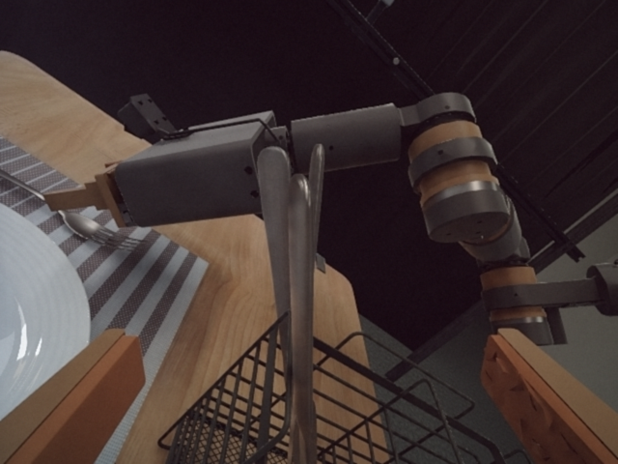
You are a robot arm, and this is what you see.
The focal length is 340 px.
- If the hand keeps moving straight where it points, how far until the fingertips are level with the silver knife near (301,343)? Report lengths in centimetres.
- Roughly 4.0 centimeters ahead of the tips.
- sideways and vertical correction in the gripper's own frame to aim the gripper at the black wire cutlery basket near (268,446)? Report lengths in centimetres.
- To center the black wire cutlery basket near (268,446) on the tool axis, the gripper moves 1.4 centimeters to the left and 5.6 centimeters down.
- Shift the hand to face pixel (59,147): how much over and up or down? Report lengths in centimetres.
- Go 27.1 centimeters to the left and 3.0 centimeters up.
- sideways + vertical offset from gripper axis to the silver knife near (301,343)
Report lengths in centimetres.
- Aligning the claw with the silver knife near (301,343) in the gripper's frame takes 0.3 centimeters to the left and 2.4 centimeters down.
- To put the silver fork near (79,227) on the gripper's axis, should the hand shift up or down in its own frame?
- For pointing at the silver fork near (79,227), the required vertical shift in the end effector's frame is down.
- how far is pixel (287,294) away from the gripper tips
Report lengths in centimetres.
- I estimate 9.6 centimeters.
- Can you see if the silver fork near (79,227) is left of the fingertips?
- yes
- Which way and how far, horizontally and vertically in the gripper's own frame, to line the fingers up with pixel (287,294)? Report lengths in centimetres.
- The alignment correction needed for pixel (287,294) in the end effector's frame is 1.1 centimeters to the left and 3.1 centimeters down.
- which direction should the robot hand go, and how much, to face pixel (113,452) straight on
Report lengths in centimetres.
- 11.6 centimeters to the left and 13.5 centimeters down to line up with pixel (113,452).
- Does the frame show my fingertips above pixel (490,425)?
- Yes.
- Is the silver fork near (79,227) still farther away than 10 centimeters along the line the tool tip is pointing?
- yes
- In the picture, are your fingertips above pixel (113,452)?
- Yes.
